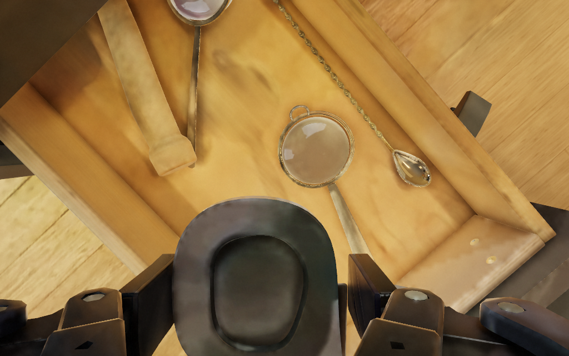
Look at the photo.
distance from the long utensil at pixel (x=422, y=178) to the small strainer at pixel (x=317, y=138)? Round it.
Approximately 0.12 m.

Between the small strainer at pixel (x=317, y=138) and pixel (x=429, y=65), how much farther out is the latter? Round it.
Approximately 0.62 m.

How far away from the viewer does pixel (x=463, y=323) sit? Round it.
Approximately 0.08 m.

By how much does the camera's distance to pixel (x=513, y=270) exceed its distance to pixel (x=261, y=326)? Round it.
Approximately 0.15 m.

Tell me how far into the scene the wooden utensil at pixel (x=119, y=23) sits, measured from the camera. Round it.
Approximately 0.30 m.

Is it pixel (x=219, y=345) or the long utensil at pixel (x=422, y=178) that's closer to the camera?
Pixel (x=219, y=345).

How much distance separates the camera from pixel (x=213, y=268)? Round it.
Approximately 0.11 m.

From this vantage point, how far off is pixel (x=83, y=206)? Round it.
Approximately 0.26 m.

